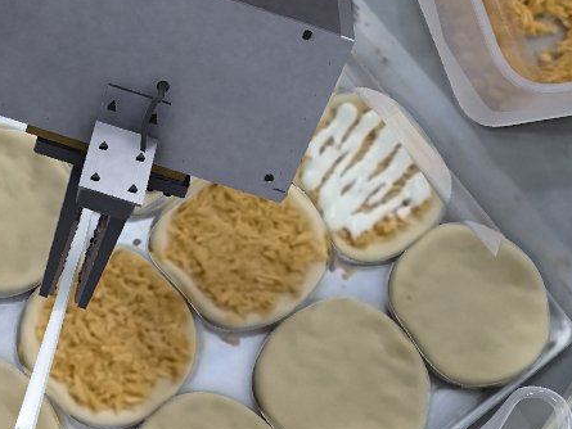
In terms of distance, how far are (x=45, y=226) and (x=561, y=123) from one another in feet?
1.178

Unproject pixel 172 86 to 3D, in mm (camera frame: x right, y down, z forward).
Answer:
(-46, -52, 560)

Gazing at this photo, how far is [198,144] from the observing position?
1.887ft

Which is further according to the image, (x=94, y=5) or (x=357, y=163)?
(x=357, y=163)

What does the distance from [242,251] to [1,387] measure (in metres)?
0.165

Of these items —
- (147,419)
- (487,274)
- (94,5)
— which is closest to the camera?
(94,5)

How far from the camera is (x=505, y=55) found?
0.913 metres

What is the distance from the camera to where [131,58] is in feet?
1.814

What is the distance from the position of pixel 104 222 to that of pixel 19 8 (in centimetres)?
11.6

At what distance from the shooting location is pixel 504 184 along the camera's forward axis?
89.5 centimetres

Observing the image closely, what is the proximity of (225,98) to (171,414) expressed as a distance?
256mm

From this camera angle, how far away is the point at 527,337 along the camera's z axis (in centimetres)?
84.6

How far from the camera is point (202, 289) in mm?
795

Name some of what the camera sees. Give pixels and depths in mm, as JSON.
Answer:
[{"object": "chicken topped dough round", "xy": [266, 275], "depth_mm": 808}]

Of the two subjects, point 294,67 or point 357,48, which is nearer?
point 294,67

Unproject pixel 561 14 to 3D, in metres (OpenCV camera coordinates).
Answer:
(0.184, -0.135, 0.942)

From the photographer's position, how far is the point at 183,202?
81.3 cm

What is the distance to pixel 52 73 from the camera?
0.556 m
